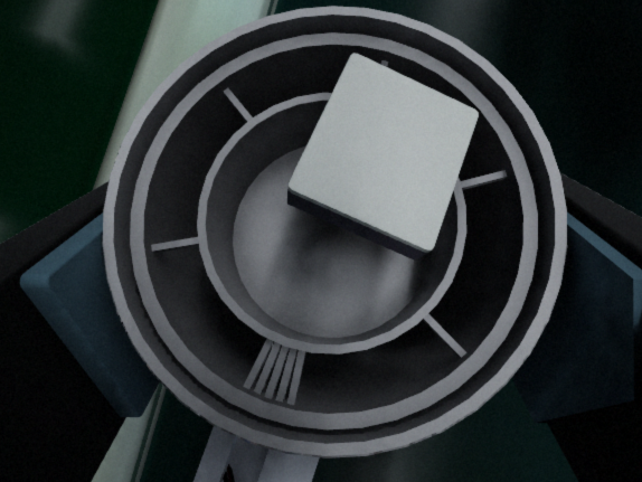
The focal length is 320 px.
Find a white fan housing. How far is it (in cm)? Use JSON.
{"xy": [319, 300], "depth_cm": 5.6}
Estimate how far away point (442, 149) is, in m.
0.040
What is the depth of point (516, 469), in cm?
11.2
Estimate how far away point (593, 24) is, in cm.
13.7
